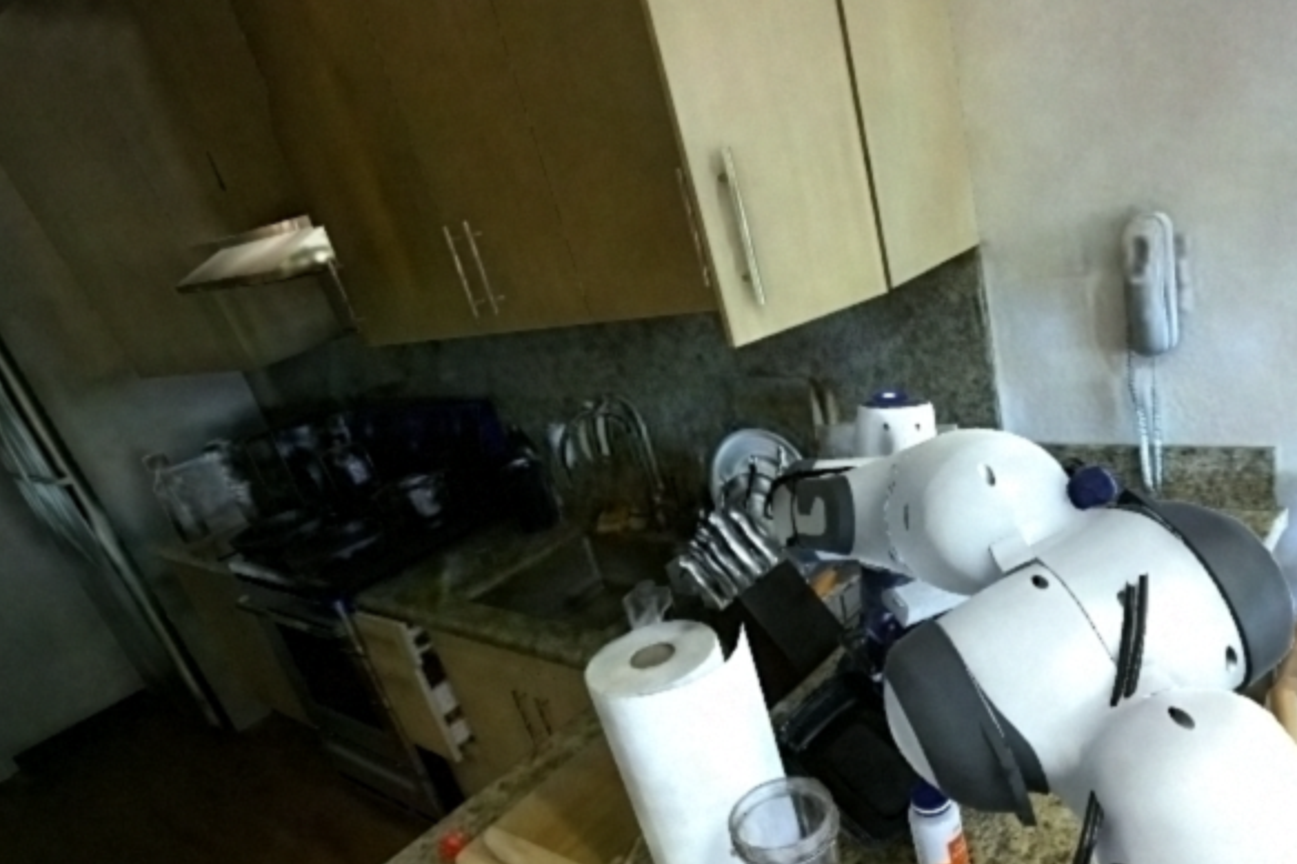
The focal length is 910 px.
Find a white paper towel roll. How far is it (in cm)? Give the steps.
Position in the image: (685, 769)
Opposite edges: (625, 786), (774, 743)
Size in pixels = sqrt((774 - 625)^2 + (786 - 743)^2) = 155 px
Physical size ≈ 16.0 cm
Depth = focal length * physical size / size in pixels = 910 * 16.0 / 155 = 93.9 cm
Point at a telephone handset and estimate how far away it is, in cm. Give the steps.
Position in the image: (1144, 323)
Opposite edges: (1140, 217), (1148, 357)
Size in pixels = sqrt((1148 - 1140)^2 + (357 - 217)^2) = 140 px
Physical size ≈ 21.1 cm
Depth = focal length * physical size / size in pixels = 910 * 21.1 / 140 = 137.2 cm
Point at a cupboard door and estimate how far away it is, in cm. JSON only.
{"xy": [769, 112], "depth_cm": 119.6}
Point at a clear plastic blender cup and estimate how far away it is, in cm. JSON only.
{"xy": [800, 856], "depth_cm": 80.6}
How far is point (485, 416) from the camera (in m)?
2.665
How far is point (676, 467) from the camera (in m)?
2.301
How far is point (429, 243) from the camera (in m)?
1.979
